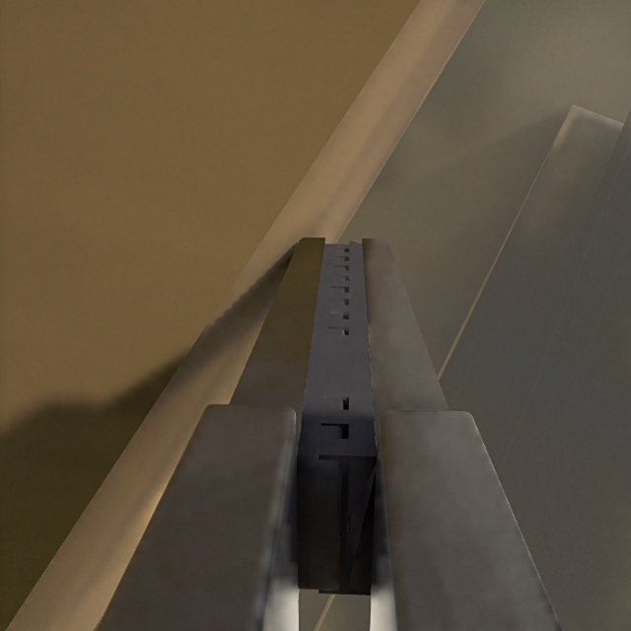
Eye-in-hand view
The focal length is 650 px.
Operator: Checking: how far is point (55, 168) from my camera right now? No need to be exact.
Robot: 8 cm
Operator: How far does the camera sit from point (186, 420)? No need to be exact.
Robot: 8 cm
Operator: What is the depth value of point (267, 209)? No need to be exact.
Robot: 8 cm
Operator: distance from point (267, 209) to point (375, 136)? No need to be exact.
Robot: 4 cm
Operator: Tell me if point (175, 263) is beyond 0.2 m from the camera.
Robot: no
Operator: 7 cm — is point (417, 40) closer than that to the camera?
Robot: no
